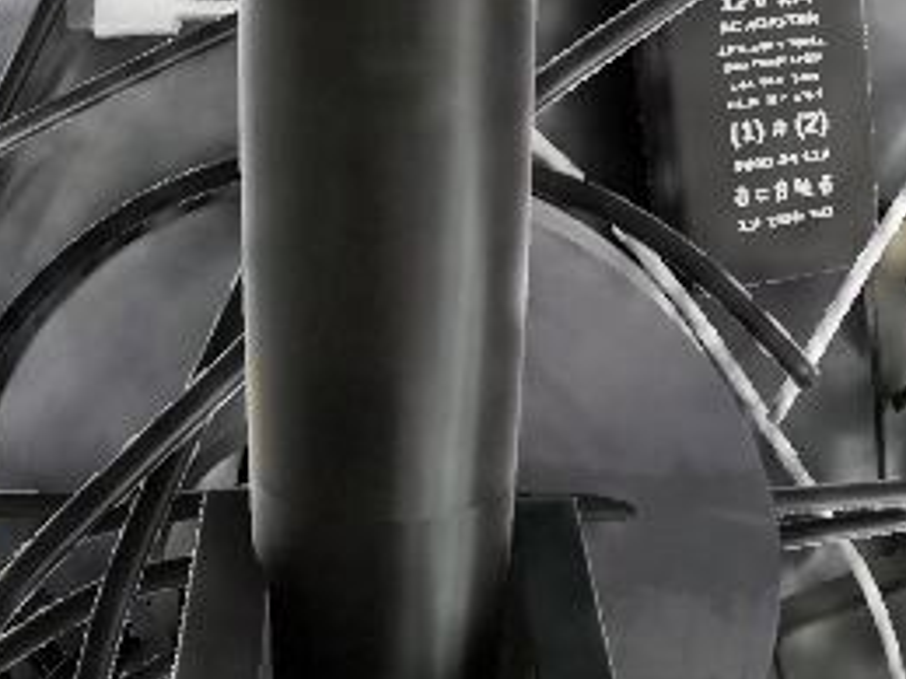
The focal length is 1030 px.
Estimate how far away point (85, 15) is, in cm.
20.9
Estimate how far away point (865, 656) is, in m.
0.246
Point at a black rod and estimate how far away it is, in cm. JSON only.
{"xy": [418, 22], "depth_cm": 7.1}
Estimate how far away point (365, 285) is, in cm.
7.7
